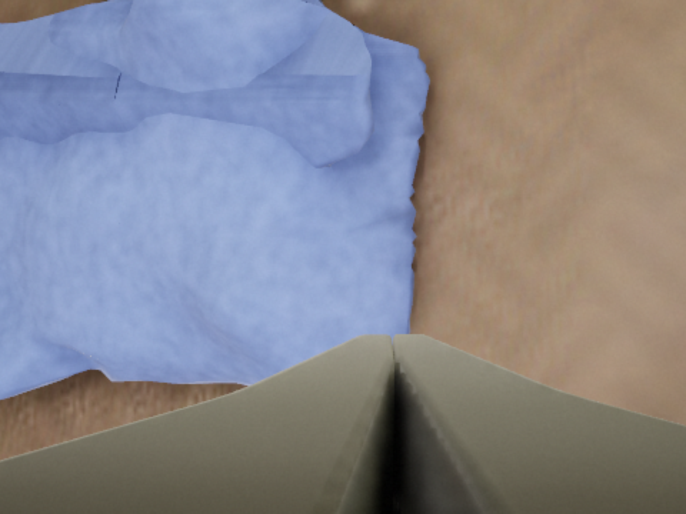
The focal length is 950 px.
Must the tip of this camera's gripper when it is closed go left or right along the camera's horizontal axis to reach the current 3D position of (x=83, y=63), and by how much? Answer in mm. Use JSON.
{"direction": "left", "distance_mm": 53}

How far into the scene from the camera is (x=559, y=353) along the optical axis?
0.165 metres

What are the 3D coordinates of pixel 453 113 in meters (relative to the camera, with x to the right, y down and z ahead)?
(0.021, -0.027, 0.178)

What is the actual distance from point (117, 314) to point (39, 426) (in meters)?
0.051

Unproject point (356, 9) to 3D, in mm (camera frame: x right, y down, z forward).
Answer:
(3, -49, 189)

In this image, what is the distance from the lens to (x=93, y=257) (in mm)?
184

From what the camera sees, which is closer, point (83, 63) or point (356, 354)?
point (356, 354)

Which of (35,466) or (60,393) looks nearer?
(35,466)

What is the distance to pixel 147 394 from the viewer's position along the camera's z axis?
207 mm

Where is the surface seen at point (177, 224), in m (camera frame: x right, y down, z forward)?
(-0.030, -0.006, 0.174)

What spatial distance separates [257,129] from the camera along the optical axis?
0.544ft

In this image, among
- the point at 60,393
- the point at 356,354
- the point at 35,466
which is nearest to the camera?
the point at 35,466

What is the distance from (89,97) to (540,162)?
84 mm

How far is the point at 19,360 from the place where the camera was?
0.198 m

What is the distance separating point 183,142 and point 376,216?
0.037 metres

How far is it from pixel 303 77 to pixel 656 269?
0.067m

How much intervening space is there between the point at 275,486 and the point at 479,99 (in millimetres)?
156

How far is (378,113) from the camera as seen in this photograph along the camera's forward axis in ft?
0.564

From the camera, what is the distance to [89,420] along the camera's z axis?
0.702ft

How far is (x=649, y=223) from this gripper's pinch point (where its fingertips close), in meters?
0.095

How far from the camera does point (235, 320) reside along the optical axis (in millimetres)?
166

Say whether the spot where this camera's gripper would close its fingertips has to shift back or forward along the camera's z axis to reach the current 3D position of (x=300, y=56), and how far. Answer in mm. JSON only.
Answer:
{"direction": "forward", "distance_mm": 83}

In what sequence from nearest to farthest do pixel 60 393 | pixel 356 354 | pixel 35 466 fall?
pixel 35 466
pixel 356 354
pixel 60 393

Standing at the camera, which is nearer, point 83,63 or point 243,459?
point 243,459

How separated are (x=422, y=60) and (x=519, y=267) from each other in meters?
0.044

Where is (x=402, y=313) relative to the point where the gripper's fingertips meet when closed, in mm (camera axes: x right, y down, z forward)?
(7, -2, 96)

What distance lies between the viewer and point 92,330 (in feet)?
0.619
